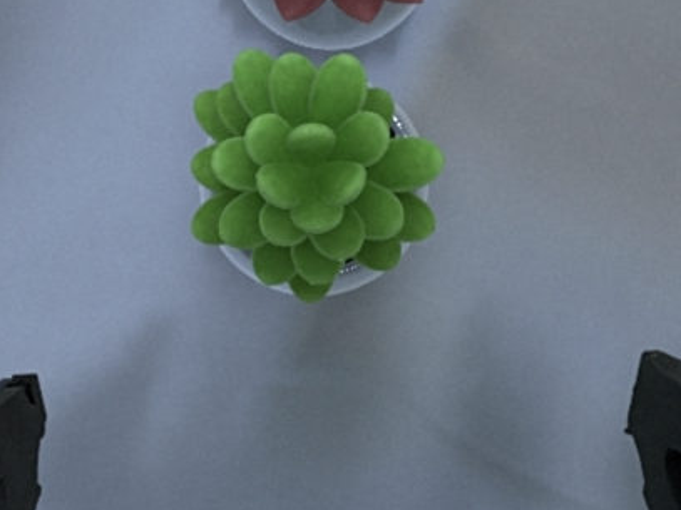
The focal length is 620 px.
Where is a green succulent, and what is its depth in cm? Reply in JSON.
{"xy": [323, 223], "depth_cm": 12.7}
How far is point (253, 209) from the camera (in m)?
0.143
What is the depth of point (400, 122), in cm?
16.2
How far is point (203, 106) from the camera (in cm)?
15.5
